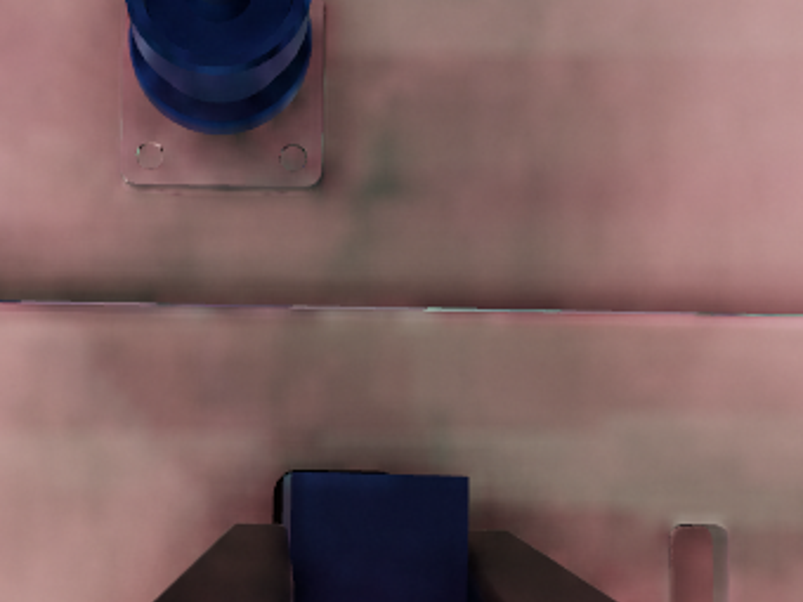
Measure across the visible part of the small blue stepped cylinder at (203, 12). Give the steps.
True span: about 1.3 cm
Endpoints: (127, 12), (309, 12)
Apparent span = 309 - 127 = 182 px
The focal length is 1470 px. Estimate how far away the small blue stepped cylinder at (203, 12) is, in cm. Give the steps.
Distance = focal length * true span / apparent span = 1470 * 1.3 / 182 = 10.5 cm
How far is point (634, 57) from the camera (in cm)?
12.9
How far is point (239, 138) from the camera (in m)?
0.127
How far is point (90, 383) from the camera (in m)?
0.119
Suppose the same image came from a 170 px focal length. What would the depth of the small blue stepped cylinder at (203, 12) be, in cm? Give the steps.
Distance = focal length * true span / apparent span = 170 * 1.3 / 182 = 1.2 cm
